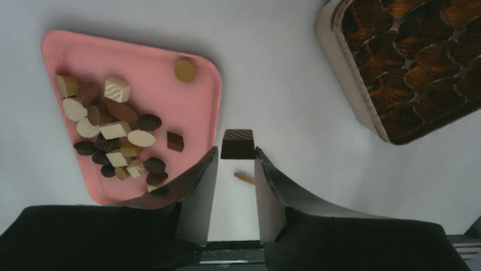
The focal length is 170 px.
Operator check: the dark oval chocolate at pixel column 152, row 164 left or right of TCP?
left
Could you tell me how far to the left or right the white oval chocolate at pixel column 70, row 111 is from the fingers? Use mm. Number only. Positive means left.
241
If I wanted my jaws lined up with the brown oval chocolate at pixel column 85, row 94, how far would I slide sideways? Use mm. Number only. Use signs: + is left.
202
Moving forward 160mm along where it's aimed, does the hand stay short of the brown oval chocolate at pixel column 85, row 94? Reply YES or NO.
NO.
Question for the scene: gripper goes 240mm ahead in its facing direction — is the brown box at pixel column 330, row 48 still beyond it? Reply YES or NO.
NO.
